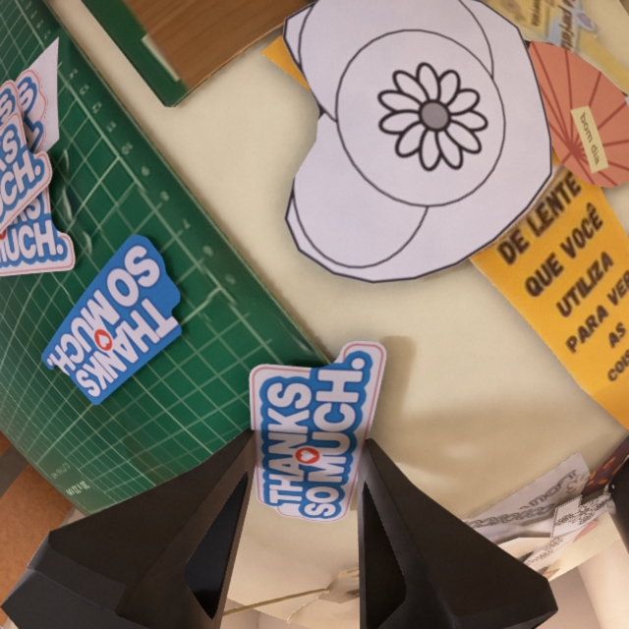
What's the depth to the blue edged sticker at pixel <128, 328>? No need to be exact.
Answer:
approximately 4 inches
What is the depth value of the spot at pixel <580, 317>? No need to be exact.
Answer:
approximately 3 inches
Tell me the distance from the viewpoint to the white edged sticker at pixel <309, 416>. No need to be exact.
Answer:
approximately 4 inches
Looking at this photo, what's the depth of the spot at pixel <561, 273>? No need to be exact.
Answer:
approximately 3 inches
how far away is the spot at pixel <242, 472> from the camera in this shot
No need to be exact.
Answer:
approximately 3 inches
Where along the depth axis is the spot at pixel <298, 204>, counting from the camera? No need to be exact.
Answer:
approximately 3 inches
